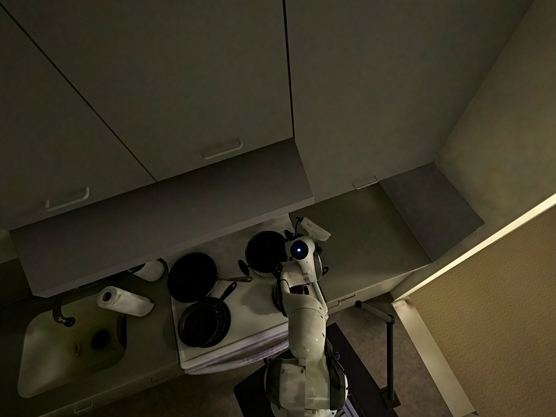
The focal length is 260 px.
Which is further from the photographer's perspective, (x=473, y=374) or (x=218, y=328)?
(x=473, y=374)

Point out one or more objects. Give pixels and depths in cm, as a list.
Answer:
- white paper towel roll [113,302]: 113.2 cm
- black frying pan [184,278]: 143.7 cm
- pale lavender bar [278,349]: 127.9 cm

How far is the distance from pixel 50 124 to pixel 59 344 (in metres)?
1.658

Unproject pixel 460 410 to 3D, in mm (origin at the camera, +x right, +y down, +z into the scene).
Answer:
(1223, 1354, 1743)

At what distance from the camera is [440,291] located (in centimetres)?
211.7

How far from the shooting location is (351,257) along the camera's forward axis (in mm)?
1408

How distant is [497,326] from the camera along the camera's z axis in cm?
195.8

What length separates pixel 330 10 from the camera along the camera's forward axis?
478 millimetres

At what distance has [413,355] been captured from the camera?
1.925m

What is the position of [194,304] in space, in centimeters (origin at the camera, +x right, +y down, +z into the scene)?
(-42.7, 49.1, 133.3)

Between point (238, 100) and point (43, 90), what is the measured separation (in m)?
0.337

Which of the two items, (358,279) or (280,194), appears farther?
(358,279)

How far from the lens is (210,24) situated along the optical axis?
1.429 ft

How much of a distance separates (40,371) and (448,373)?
2.547m

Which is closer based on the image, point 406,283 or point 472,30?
point 472,30

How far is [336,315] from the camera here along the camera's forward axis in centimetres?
211.5

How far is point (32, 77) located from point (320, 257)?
4.203 ft

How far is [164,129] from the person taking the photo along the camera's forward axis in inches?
22.35
